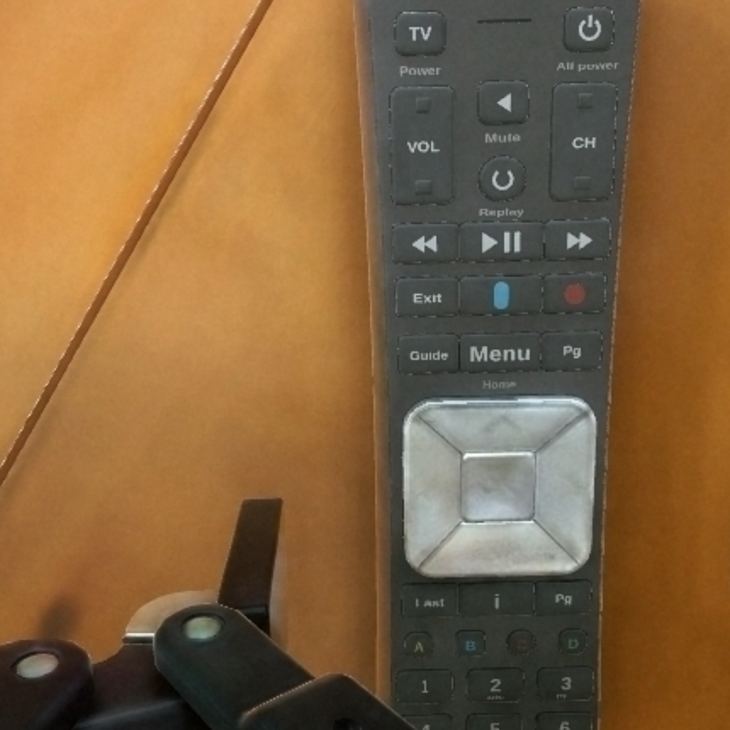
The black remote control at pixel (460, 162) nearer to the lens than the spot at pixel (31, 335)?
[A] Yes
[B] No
A

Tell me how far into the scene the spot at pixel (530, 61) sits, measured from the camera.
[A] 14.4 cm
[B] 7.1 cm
A

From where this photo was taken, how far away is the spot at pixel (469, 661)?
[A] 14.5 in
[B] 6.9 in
B

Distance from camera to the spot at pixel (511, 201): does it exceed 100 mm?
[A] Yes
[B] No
A

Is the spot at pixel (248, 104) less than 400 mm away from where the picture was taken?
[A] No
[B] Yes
B

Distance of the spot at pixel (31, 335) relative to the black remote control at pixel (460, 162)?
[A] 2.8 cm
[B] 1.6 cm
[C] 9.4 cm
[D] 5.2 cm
C

